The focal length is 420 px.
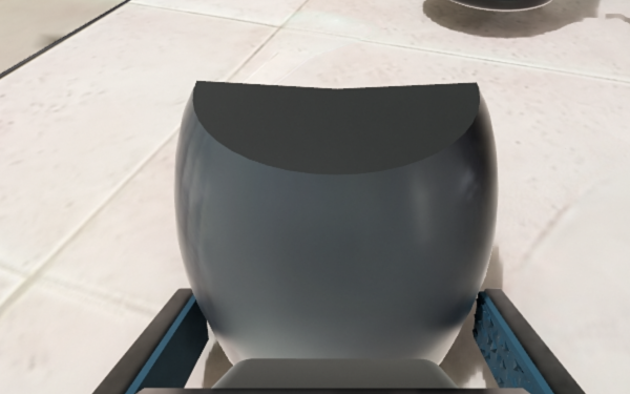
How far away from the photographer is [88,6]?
0.374m

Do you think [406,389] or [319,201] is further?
[319,201]

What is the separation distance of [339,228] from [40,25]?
35.0 cm

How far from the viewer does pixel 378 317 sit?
0.346ft

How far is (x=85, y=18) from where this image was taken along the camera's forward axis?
14.70 inches

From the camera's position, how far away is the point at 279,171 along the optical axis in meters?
0.105

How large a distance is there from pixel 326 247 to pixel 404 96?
5.4 centimetres

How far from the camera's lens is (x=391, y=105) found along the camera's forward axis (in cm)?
12.2

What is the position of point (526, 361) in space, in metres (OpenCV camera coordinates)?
(0.054, 0.042, 0.101)

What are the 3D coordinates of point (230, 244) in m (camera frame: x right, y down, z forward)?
(-0.022, 0.013, 0.112)

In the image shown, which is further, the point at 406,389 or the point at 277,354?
the point at 277,354

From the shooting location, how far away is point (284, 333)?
108 millimetres

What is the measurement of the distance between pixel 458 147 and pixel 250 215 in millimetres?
58

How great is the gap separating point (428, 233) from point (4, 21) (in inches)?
13.92

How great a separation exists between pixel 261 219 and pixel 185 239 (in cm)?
3.0

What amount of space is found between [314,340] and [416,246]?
0.036m

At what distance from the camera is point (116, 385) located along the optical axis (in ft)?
0.326

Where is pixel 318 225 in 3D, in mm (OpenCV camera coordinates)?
(1, 7, 104)

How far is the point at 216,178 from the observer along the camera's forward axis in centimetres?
11.4

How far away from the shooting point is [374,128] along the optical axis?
0.376 ft
